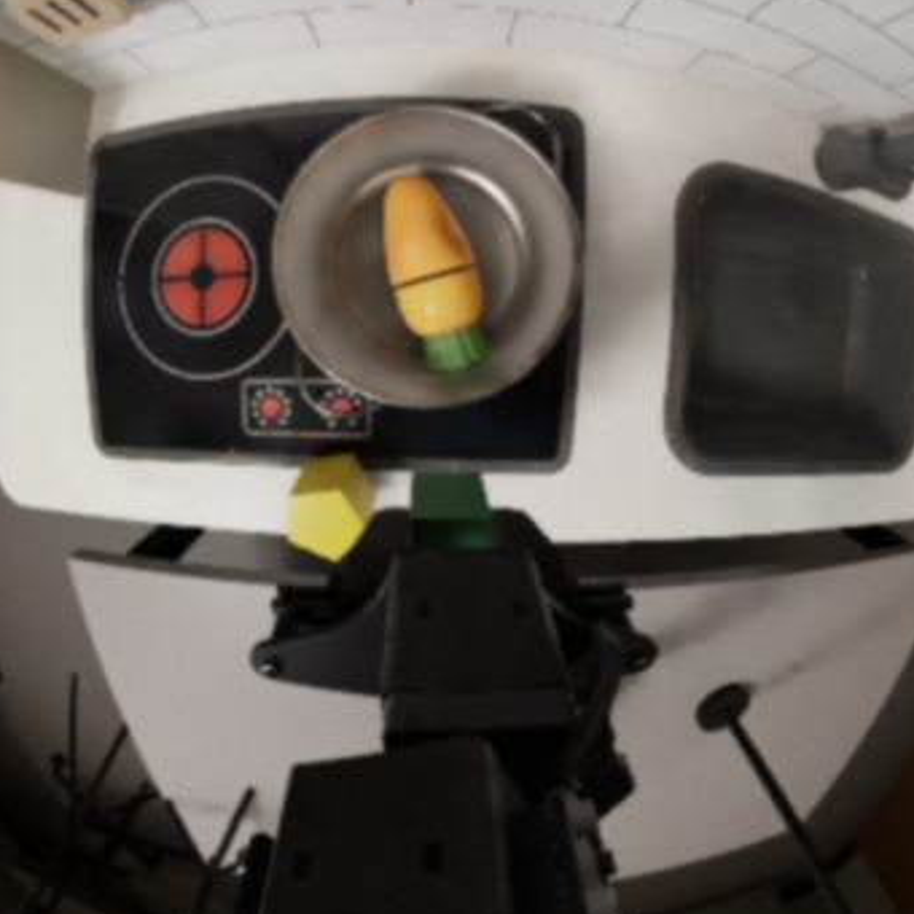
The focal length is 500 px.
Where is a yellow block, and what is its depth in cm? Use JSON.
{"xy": [321, 522], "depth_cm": 22.3}
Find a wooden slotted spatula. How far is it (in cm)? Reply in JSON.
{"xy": [63, 14], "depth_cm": 10.3}
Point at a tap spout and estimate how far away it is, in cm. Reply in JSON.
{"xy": [891, 149], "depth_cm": 15.0}
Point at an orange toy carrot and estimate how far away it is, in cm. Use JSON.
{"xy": [439, 310], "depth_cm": 19.8}
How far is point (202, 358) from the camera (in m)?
0.24
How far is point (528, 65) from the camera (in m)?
0.20
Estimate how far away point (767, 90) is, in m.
0.19
